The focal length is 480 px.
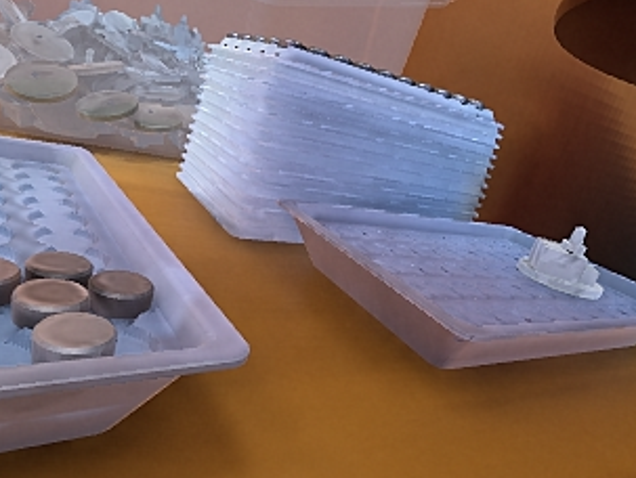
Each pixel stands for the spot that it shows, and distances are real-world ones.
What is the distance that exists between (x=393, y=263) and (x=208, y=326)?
9.8 centimetres

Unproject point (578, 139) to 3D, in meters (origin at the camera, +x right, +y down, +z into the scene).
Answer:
(0.506, -0.185, 0.969)

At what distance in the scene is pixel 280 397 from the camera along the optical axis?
0.101m

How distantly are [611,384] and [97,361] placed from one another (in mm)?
154

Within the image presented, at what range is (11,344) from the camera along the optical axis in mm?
70

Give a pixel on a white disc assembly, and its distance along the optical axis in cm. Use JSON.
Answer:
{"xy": [544, 261], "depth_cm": 18.6}

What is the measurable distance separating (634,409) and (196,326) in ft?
0.434

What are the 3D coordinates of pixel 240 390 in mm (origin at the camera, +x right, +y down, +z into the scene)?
(-17, 33, 99)

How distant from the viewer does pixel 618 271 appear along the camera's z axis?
1272 millimetres

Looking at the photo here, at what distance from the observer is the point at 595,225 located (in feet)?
3.691

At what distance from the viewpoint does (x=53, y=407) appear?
65mm

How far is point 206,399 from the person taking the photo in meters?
0.094

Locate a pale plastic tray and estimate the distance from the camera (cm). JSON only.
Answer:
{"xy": [473, 277], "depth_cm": 17.3}

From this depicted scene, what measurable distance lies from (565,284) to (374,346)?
9.1 centimetres

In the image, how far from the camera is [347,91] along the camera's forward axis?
20.3 centimetres

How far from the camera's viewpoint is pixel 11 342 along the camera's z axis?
0.231 feet
